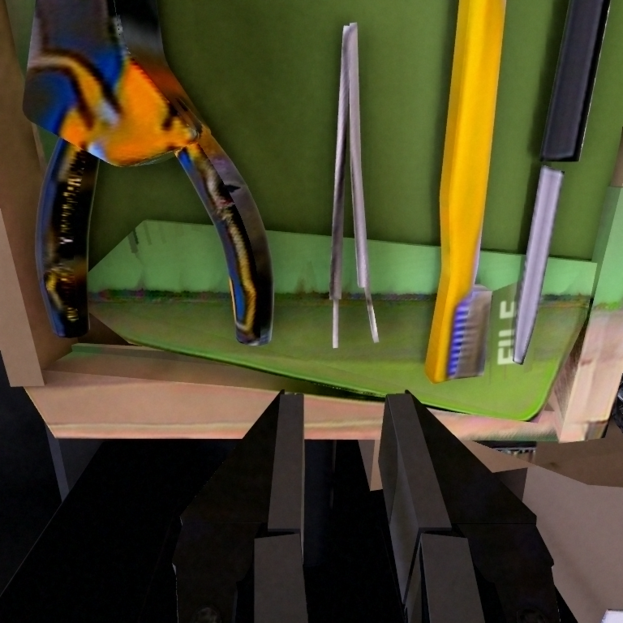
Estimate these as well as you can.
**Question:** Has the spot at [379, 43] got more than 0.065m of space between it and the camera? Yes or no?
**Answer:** yes

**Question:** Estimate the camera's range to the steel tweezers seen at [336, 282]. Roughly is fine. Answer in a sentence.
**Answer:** The steel tweezers seen at [336, 282] is at a depth of 0.14m.

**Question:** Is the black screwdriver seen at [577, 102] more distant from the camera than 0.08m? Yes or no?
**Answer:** yes

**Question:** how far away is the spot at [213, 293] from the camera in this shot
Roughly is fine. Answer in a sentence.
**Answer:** From the lens, the spot at [213, 293] is about 0.15m away.

